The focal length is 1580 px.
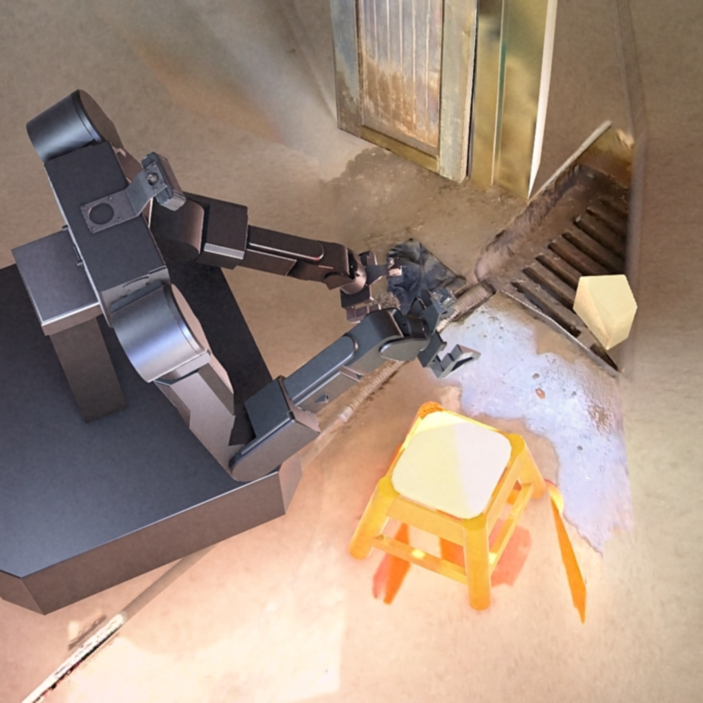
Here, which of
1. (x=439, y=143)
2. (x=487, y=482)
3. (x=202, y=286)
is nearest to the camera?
(x=487, y=482)

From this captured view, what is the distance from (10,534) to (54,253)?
0.533 meters

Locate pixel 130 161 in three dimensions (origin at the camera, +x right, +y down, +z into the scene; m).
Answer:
(-0.375, -0.322, 2.690)

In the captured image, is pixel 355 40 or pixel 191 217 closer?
pixel 191 217

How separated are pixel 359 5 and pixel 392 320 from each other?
2.520 feet

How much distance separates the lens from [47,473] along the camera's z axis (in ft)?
9.263

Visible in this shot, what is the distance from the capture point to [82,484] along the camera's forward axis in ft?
9.227

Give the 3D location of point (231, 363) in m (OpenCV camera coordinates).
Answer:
(-0.222, 0.022, 2.914)

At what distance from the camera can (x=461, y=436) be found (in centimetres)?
279.8

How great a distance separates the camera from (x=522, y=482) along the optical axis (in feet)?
9.696

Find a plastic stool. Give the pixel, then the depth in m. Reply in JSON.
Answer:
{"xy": [440, 460], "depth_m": 2.779}

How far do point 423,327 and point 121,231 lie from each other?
21.05 inches

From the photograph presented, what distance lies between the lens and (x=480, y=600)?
2.910 metres

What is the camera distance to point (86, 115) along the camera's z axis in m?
2.536

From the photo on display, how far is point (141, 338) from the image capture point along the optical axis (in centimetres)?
237.5

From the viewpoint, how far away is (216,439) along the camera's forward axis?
2.627 metres

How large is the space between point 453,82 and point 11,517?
118.7 cm

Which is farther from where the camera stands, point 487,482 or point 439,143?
point 439,143
